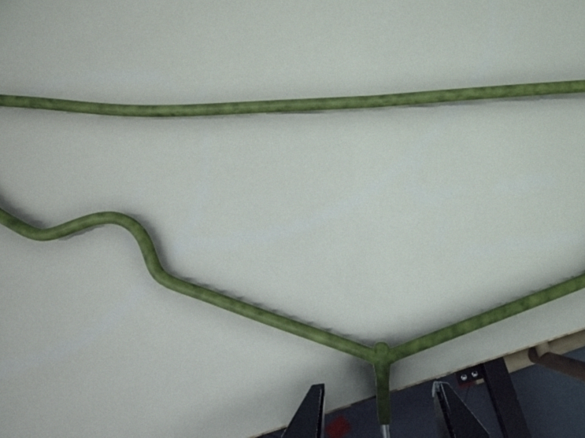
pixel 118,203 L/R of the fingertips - Left.
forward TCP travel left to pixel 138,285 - 3.0 cm.
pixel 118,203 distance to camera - 13.6 cm.
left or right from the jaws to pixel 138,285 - Left.
